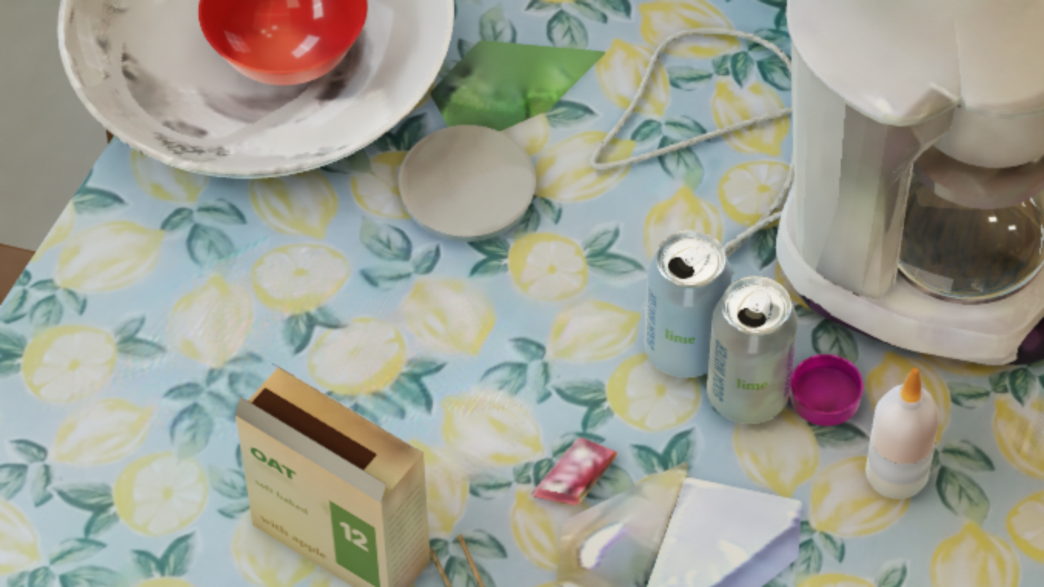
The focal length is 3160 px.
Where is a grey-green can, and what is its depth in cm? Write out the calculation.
Position in the image: (769, 318)
Edge pixels: (710, 346), (794, 353)
Size in pixels = sqrt((794 - 710)**2 + (353 - 346)**2) = 84 px
Actual size ~ 6.5 cm
Depth = focal length * actual size / size in pixels = 3160 * 6.5 / 84 = 244.5 cm
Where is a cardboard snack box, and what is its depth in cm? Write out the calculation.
Position in the image: (361, 495)
Edge pixels: (237, 427), (429, 544)
Size in pixels = sqrt((429 - 237)**2 + (544 - 427)**2) = 225 px
Actual size ~ 17.6 cm
Depth = focal length * actual size / size in pixels = 3160 * 17.6 / 225 = 247.2 cm
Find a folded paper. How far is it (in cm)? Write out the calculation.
Position in the image: (701, 540)
Edge pixels: (665, 537), (775, 575)
Size in pixels = sqrt((775 - 665)**2 + (575 - 537)**2) = 116 px
Actual size ~ 9.1 cm
Depth = focal length * actual size / size in pixels = 3160 * 9.1 / 116 = 247.9 cm
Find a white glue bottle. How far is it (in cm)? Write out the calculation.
Position in the image: (904, 456)
Edge pixels: (870, 437), (934, 448)
Size in pixels = sqrt((934 - 870)**2 + (448 - 437)**2) = 65 px
Actual size ~ 4.9 cm
Depth = focal length * actual size / size in pixels = 3160 * 4.9 / 65 = 238.2 cm
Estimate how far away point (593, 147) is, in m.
2.629
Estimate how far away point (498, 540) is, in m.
2.436
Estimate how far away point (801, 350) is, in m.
2.529
